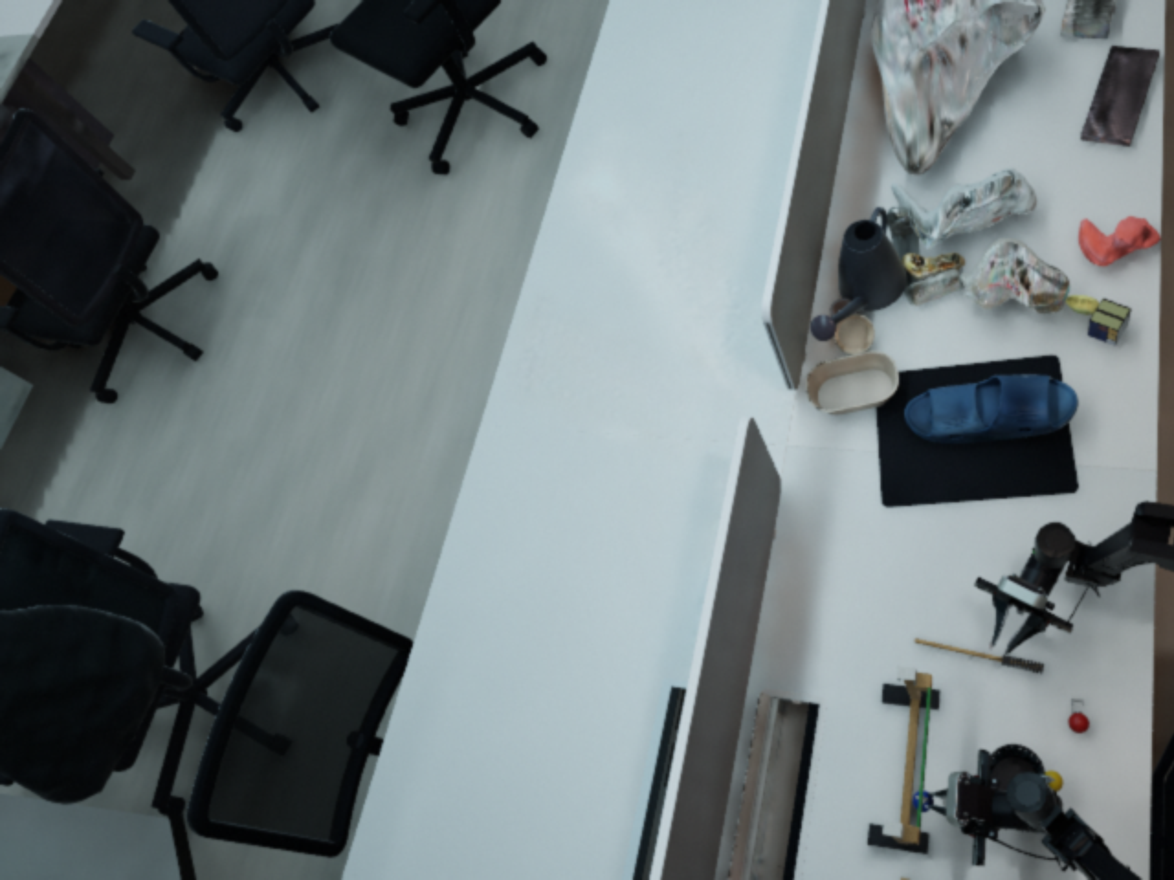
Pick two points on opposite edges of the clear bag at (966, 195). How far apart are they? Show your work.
Actual size ≈ 29.1 cm
Edges: (888, 225), (1021, 174)
Size in pixels = √((1021 - 888)² + (225 - 174)²) = 142 px
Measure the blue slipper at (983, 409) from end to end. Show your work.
Actual size ≈ 32.8 cm
Edges: (904, 417), (1078, 400)
Size in pixels = √((1078 - 904)² + (417 - 400)²) = 175 px
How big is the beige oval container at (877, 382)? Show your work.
Actual size ≈ 18.9 cm
Edges: (807, 392), (898, 374)
Size in pixels = √((898 - 807)² + (392 - 374)²) = 93 px
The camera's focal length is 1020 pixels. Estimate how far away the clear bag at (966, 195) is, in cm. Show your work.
Distance = focal length · actual size / size in pixels = 1020 · 29.1 / 142 = 209.0 cm
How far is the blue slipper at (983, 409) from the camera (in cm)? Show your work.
Distance = focal length · actual size / size in pixels = 1020 · 32.8 / 175 = 191.2 cm
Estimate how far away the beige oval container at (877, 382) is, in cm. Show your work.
Distance = focal length · actual size / size in pixels = 1020 · 18.9 / 93 = 207.3 cm
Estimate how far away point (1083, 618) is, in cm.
181.5
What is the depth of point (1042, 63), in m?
2.368
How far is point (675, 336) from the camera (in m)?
2.302
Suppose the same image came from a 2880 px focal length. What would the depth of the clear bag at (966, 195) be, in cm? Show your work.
Distance = focal length · actual size / size in pixels = 2880 · 29.1 / 142 = 590.2 cm
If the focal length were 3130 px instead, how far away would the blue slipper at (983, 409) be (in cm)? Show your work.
Distance = focal length · actual size / size in pixels = 3130 · 32.8 / 175 = 586.7 cm
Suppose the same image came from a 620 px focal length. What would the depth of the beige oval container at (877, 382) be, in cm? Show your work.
Distance = focal length · actual size / size in pixels = 620 · 18.9 / 93 = 126.0 cm
